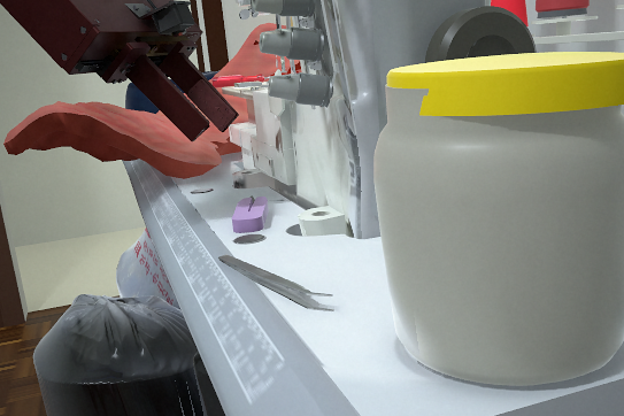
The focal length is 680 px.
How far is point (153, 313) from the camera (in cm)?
131.7
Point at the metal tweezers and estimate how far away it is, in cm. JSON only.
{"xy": [271, 284], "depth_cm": 42.6}
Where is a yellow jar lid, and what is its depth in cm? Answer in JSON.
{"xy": [622, 83], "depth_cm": 24.9}
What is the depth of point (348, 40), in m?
0.49
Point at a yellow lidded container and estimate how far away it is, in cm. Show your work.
Location: (517, 247)
Edges: (488, 383), (512, 114)
Apparent span = sqrt((512 - 488)^2 + (383 - 114)^2) = 270 px
Physical span: about 10.7 cm
Depth = focal length * physical span / apparent span = 680 * 10.7 / 270 = 26.9 cm
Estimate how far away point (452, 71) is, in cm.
25.2
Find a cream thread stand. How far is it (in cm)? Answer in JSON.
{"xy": [564, 30], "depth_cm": 76.3}
